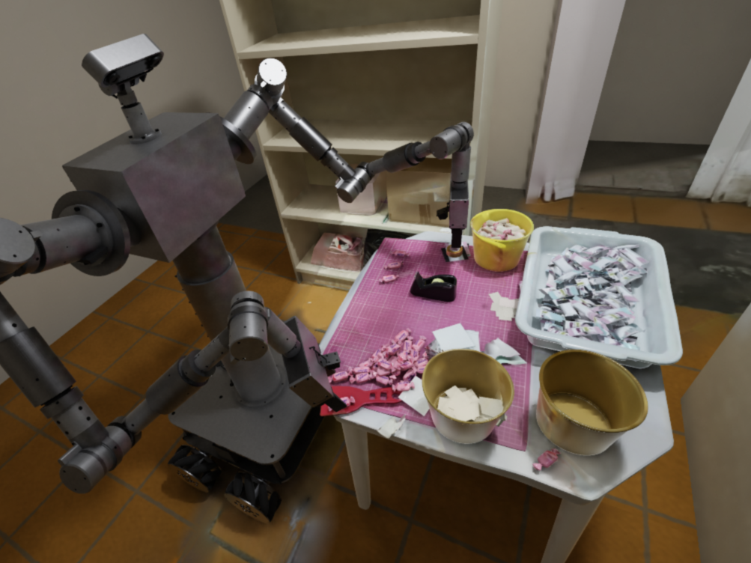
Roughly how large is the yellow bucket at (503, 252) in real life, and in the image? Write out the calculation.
Actual span ≈ 18.0 cm
Edge pixels: (502, 209), (502, 271)
Span in pixels = 271 - 209 = 62 px
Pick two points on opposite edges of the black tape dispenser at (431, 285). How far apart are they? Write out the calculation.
Actual span ≈ 11.2 cm
Edge pixels: (412, 282), (456, 289)
Span in pixels = √((456 - 412)² + (289 - 282)²) = 45 px
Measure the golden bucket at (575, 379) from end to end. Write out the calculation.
Actual span ≈ 18.1 cm
Edge pixels: (541, 429), (625, 368)
Span in pixels = √((625 - 541)² + (429 - 368)²) = 104 px
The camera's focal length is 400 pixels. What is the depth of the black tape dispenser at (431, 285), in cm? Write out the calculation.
Distance = focal length · actual span / span in pixels = 400 · 11.2 / 45 = 99.6 cm
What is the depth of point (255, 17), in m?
1.625
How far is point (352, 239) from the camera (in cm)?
214.9
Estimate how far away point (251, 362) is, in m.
1.272
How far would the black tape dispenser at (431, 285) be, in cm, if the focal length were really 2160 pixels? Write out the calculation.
Distance = focal length · actual span / span in pixels = 2160 · 11.2 / 45 = 537.6 cm
